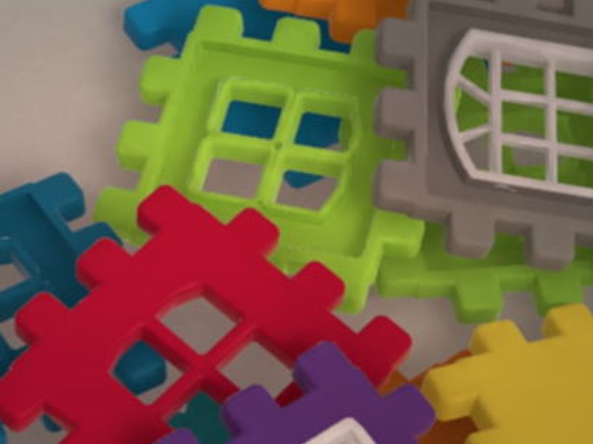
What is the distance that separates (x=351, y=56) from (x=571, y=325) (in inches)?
2.51

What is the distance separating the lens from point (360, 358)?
469 millimetres

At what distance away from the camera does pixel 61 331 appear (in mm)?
466

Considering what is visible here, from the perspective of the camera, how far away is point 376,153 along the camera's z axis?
509 mm

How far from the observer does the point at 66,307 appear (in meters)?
0.47

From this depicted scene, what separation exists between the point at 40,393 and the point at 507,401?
77mm

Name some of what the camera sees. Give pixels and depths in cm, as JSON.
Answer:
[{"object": "purple waffle block", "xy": [337, 405], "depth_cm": 45.7}, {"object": "teal blue waffle block", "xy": [0, 224], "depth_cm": 49.8}, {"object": "grey waffle block", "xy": [564, 219], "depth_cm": 49.9}]

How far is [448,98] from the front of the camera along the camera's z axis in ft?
1.66

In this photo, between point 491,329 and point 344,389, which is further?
point 491,329

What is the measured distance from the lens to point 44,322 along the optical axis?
1.530 feet

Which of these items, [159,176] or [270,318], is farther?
[159,176]

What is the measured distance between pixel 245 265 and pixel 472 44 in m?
0.07

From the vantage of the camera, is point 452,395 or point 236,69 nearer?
point 452,395

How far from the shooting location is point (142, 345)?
473mm

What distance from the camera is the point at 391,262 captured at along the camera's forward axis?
1.638 ft

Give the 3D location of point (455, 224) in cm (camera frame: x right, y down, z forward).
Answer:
(2.7, 0.0, 49.3)

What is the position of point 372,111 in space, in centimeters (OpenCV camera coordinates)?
(1.3, -1.9, 51.4)

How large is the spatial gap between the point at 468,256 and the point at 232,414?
0.06 m
